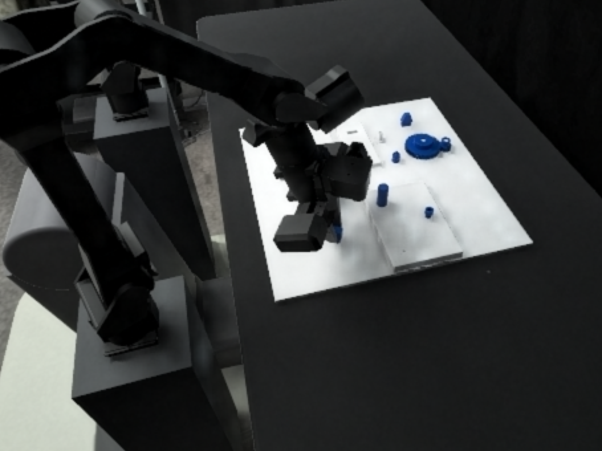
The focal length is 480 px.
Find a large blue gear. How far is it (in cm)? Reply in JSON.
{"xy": [434, 147], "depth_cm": 83.3}
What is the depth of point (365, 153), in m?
0.61
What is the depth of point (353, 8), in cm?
125.0
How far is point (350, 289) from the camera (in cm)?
65.4
